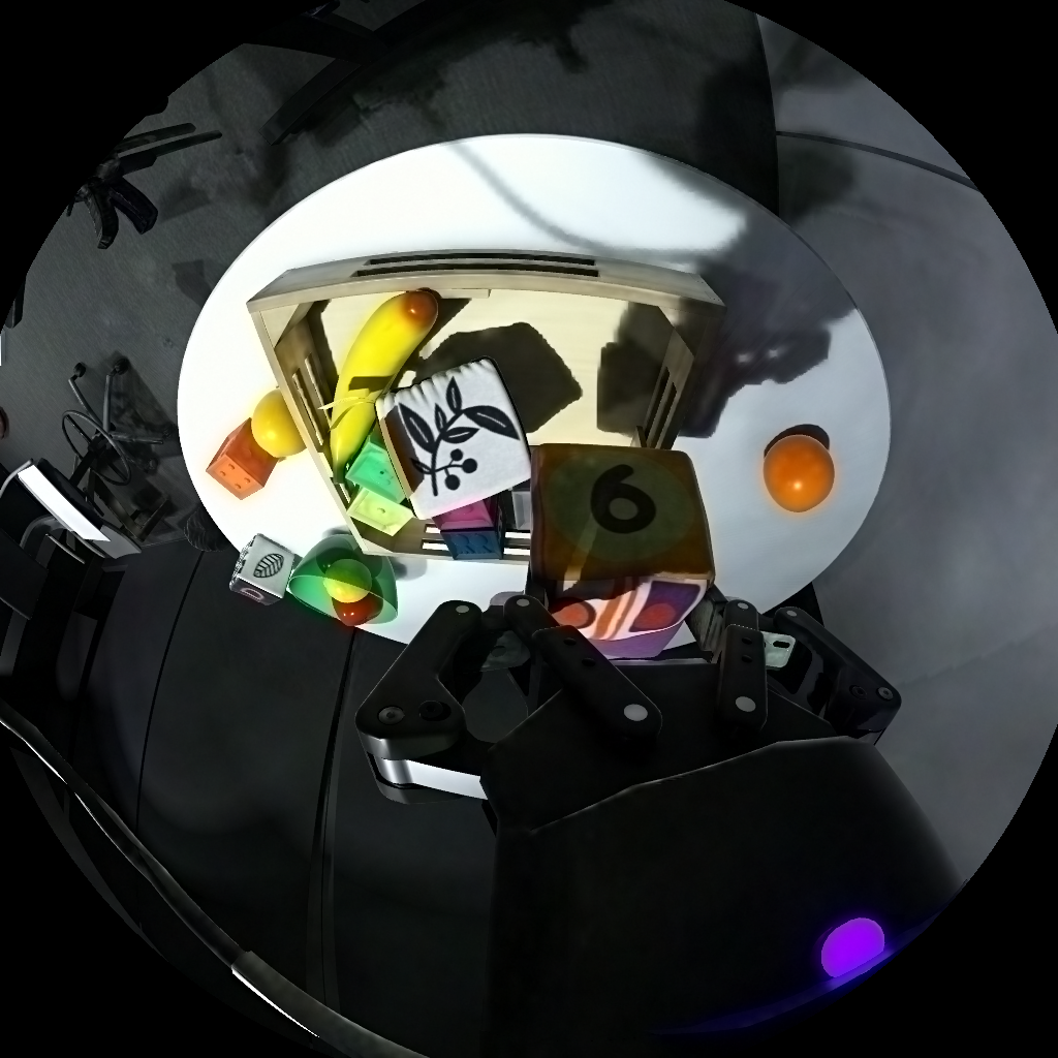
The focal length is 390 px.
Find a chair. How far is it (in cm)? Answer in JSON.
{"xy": [121, 368], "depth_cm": 84.4}
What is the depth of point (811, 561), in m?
0.498
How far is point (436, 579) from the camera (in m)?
0.575
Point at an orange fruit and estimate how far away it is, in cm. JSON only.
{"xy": [791, 472], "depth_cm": 27.4}
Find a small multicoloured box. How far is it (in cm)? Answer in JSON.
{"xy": [625, 563], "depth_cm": 13.5}
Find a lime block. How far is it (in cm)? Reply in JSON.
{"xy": [386, 515], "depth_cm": 34.4}
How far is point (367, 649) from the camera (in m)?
1.228
